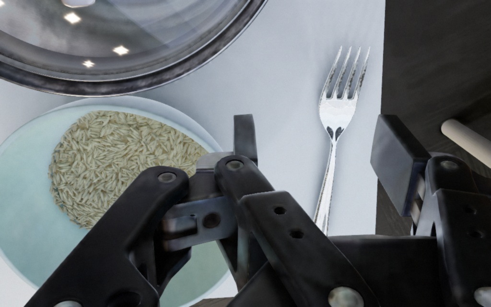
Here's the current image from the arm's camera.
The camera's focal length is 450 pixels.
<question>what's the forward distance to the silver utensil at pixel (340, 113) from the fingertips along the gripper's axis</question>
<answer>124 millimeters.</answer>
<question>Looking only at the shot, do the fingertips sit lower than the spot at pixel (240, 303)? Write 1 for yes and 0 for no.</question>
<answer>0.</answer>
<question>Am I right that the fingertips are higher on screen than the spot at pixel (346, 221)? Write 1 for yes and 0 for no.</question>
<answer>1.</answer>
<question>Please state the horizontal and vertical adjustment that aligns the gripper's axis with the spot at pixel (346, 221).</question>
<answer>Translate 59 millimeters right and 138 millimeters down.</answer>
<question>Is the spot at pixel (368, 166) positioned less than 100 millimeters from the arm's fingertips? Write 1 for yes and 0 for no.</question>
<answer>0</answer>
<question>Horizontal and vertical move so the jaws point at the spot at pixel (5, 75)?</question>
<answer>Approximately 125 millimeters left and 16 millimeters up.</answer>
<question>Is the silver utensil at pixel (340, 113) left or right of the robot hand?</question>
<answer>Right for the silver utensil at pixel (340, 113).</answer>
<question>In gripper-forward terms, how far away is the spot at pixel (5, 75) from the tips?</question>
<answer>About 29 millimeters, forward only.</answer>
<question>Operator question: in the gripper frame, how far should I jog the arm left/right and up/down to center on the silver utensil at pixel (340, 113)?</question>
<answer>Move 44 millimeters right and 44 millimeters down.</answer>
